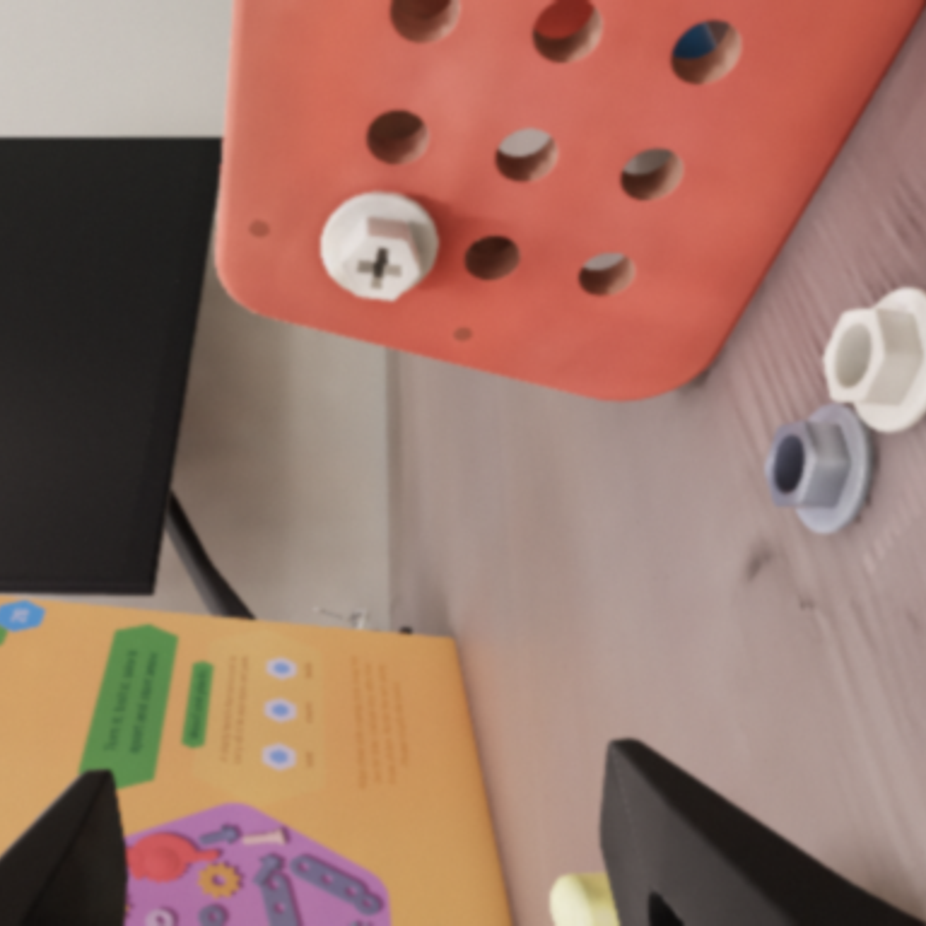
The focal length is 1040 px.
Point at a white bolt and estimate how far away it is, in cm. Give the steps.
Position in the image: (362, 256)
Opposite edges: (338, 284), (418, 205)
Apparent size = √((418 - 338)² + (284 - 205)²) = 112 px
Real size ≈ 3.3 cm
Distance from the camera = focal length × real size / apparent size = 1040 × 3.3 / 112 = 30.6 cm
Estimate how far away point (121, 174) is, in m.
1.121
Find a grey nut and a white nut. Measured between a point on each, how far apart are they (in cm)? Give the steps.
Grey nut: at (837, 456), depth ≈ 24.7 cm
White nut: at (881, 355), depth ≈ 22.3 cm
Offset in the image plane ≈ 2.2 cm
Depth offset = 24.7 - 22.3 = 2.4 cm
Distance = √(offset in the image plane² + depth offset²) = √(2.2² + 2.4²) = 3.3 cm
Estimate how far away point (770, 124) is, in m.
0.265
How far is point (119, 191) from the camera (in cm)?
110.0
